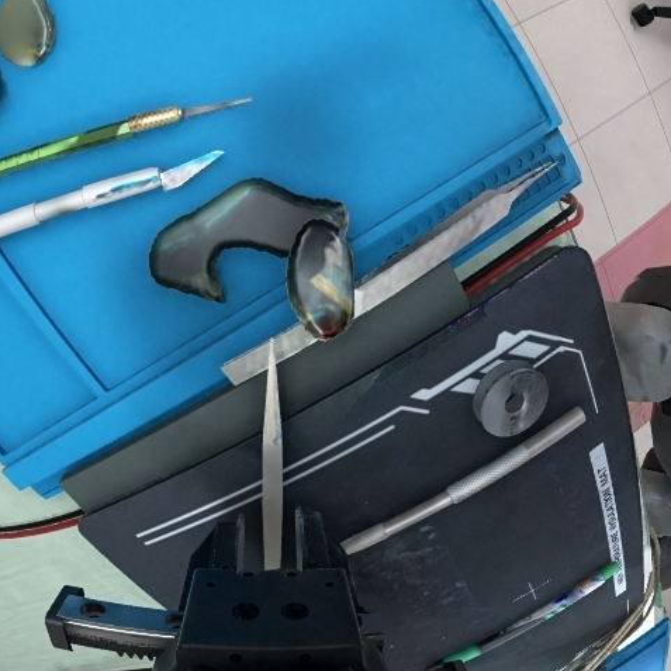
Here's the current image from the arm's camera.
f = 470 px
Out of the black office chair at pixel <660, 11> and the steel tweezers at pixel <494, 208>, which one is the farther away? The black office chair
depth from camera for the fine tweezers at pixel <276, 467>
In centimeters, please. About 17.4 centimeters
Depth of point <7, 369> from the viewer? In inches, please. About 6.7 inches
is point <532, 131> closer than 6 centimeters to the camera No
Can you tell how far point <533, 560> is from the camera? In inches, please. About 8.9 inches
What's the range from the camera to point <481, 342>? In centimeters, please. About 17.1 centimeters
